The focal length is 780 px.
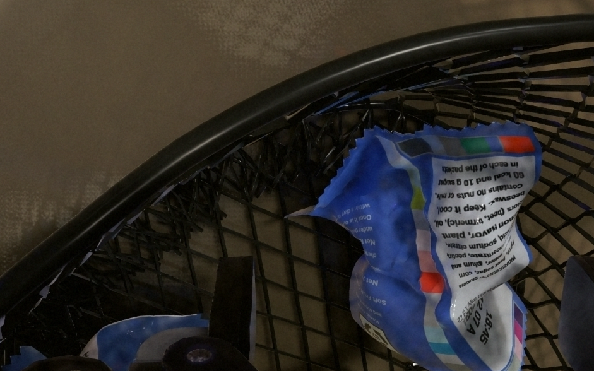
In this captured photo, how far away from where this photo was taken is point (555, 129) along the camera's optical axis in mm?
221

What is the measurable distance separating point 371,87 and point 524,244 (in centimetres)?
9.2

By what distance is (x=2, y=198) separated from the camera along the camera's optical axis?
0.612 ft

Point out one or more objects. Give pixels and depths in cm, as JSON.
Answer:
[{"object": "black basket", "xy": [264, 120], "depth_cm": 8.3}]

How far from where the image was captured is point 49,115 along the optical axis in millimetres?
183

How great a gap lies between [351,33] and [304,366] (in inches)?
3.78

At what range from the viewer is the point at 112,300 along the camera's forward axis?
0.202 meters

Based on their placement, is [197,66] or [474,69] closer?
[474,69]

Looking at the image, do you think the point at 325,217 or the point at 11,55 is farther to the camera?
the point at 325,217

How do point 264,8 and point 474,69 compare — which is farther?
point 264,8

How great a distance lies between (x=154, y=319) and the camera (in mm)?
197

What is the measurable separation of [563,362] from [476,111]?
78 millimetres

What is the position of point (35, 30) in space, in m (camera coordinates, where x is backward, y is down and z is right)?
(-0.176, -0.035, -0.060)

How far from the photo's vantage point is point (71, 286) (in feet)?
0.638

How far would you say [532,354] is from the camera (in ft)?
0.807

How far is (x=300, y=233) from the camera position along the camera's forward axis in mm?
211

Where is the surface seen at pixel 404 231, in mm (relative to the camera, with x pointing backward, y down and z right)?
(-182, 11, 25)

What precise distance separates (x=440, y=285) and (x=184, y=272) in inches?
2.69
